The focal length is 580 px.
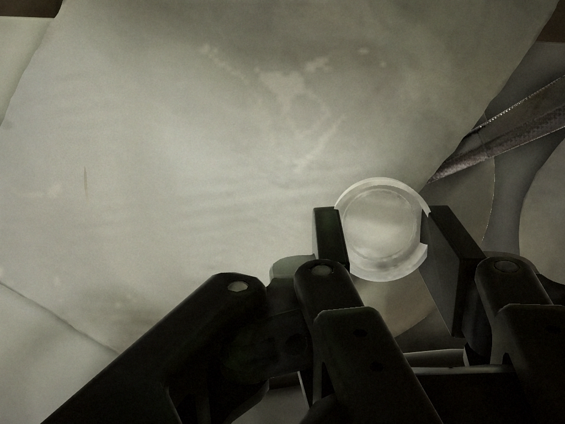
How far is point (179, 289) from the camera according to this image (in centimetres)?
25.4

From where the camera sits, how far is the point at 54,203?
25.1cm

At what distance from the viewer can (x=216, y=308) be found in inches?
4.40

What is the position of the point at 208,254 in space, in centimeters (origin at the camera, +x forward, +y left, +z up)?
(24.8, 3.2, -1.8)

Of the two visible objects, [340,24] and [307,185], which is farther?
[307,185]

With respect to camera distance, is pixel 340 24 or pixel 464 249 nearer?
pixel 464 249

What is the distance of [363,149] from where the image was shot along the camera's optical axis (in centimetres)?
23.2

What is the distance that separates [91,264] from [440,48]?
0.174 meters

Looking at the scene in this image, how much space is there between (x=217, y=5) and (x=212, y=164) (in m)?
0.062

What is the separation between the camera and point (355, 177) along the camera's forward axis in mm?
235

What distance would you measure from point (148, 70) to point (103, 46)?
19 mm

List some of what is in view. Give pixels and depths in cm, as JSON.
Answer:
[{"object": "clear round lid", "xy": [377, 222], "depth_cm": 17.1}]

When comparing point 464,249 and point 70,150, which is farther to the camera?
point 70,150

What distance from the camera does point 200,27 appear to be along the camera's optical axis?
21.6 cm

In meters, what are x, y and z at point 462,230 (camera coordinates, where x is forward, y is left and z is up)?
(0.149, -0.047, -0.005)

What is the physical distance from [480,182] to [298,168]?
0.079m

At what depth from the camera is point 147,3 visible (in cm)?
21.4

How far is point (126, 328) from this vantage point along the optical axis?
0.270 meters
